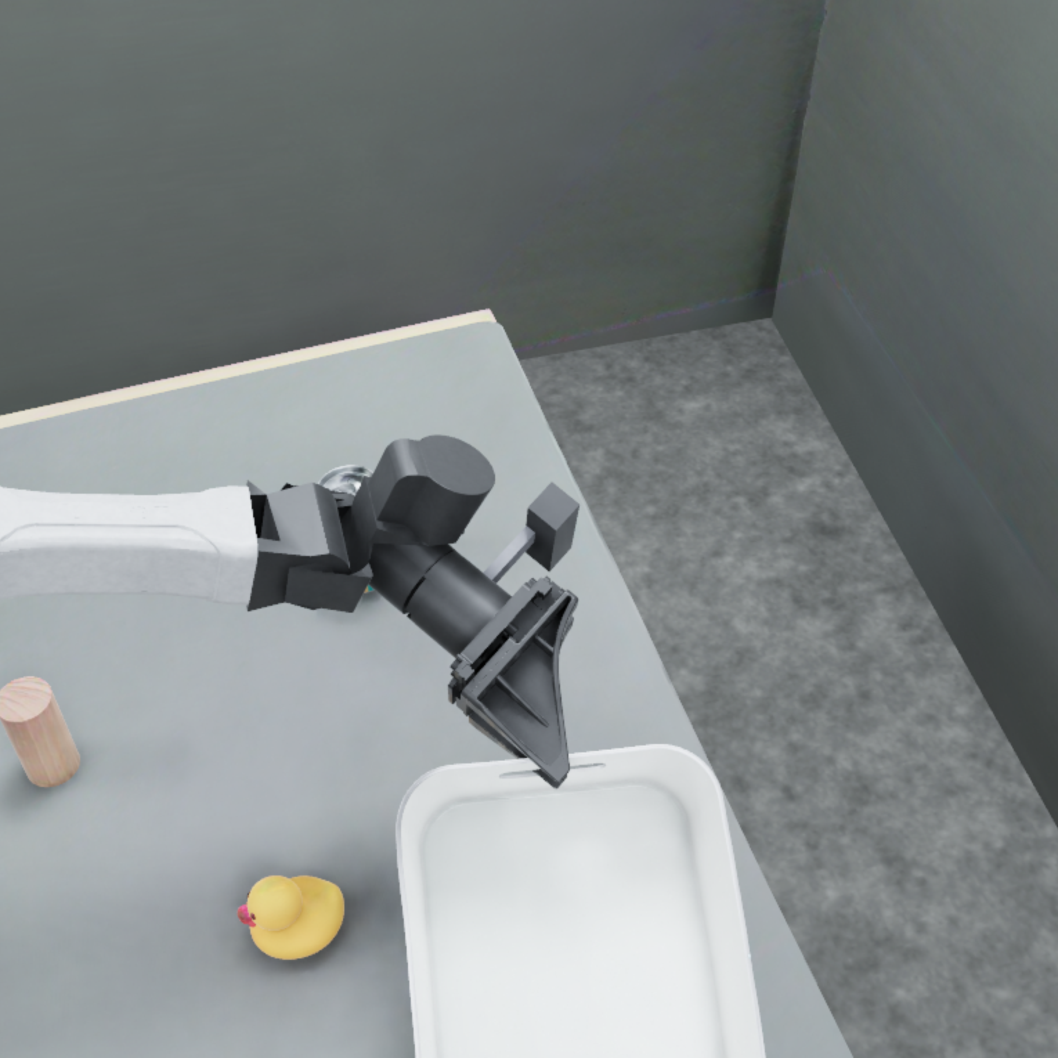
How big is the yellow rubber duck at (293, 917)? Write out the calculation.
Physical size ≈ 7.7 cm
Edges: (237, 917), (342, 917)
Size in the image = 342 - 237 = 105 px
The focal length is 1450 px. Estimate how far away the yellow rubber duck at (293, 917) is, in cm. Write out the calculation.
Depth = focal length · physical size / size in the image = 1450 · 7.7 / 105 = 106.3 cm
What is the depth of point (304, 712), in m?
1.249
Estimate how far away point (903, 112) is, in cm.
212.4
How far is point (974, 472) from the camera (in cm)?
211.5
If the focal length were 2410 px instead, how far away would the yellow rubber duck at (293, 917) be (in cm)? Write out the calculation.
Depth = focal length · physical size / size in the image = 2410 · 7.7 / 105 = 176.7 cm
